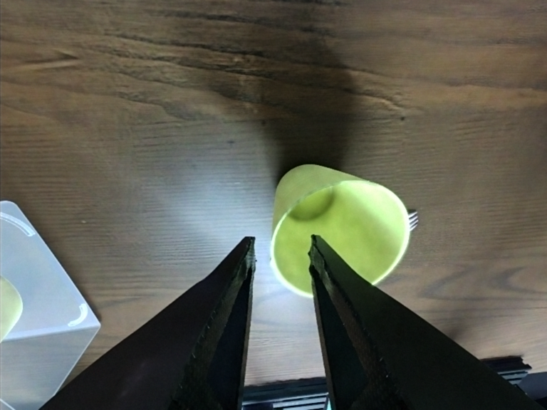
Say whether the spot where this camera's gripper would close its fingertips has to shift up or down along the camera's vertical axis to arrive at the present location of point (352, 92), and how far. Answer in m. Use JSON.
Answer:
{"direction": "up", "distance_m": 0.109}

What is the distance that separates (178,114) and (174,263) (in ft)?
0.48

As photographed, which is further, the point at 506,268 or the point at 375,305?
the point at 506,268

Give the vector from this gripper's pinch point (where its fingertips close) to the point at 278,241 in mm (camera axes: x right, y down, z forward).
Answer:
(-1, 5, 33)

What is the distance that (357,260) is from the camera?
136 millimetres

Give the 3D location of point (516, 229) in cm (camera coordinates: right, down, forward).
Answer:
(27.6, 2.8, 22.5)

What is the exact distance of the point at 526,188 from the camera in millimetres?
204

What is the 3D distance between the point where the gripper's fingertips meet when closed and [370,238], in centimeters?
7.2

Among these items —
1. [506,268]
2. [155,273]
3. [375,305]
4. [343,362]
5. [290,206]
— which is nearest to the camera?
[375,305]

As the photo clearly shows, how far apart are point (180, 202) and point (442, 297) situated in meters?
0.34

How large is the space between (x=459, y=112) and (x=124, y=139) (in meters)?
0.28

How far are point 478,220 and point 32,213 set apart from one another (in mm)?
438

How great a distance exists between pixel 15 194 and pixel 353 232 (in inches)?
11.01

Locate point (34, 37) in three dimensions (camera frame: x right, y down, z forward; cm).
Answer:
(-15.4, -10.8, 12.7)

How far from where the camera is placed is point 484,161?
0.19 m

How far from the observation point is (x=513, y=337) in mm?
317

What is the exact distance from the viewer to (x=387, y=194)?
100 millimetres

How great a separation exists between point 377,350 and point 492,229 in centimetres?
29.4

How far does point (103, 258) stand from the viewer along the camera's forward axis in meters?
0.20

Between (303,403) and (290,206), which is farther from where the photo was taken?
(303,403)

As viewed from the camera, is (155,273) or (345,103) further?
(155,273)

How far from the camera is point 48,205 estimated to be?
0.17 m

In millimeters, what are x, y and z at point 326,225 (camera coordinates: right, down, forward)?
(47, 19, 177)

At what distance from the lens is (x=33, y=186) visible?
0.16 metres

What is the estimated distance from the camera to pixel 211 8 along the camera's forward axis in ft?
0.42

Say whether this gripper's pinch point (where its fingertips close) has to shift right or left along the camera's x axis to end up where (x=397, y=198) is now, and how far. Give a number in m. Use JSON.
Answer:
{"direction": "right", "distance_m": 0.058}

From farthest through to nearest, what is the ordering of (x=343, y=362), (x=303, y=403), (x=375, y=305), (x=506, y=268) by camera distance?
(x=303, y=403) → (x=506, y=268) → (x=343, y=362) → (x=375, y=305)
